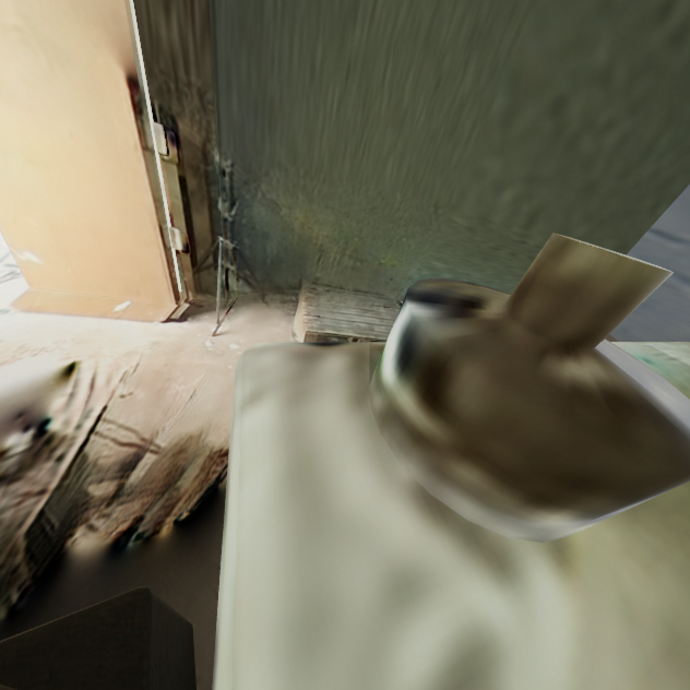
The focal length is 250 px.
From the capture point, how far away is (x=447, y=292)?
0.08 meters

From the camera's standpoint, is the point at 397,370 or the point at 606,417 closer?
the point at 606,417

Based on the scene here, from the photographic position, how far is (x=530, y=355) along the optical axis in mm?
54

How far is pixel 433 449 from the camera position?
0.195ft

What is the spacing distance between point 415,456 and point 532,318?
0.05 metres

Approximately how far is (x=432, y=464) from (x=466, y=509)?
1.4cm

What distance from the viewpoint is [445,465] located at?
5.8cm

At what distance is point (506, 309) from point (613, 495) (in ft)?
0.16

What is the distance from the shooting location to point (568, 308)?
5.6 centimetres

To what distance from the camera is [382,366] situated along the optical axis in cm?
8.3

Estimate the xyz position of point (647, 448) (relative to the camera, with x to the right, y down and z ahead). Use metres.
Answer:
(0.057, 0.019, 0.040)

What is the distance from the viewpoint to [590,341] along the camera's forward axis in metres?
0.06

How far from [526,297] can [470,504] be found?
0.181ft

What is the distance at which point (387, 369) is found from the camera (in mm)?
77

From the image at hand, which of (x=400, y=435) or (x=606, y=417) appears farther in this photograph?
(x=400, y=435)

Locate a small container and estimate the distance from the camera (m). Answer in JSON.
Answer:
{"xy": [526, 439], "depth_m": 0.045}

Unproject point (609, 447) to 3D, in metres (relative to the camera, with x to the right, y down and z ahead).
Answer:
(0.049, 0.018, 0.039)
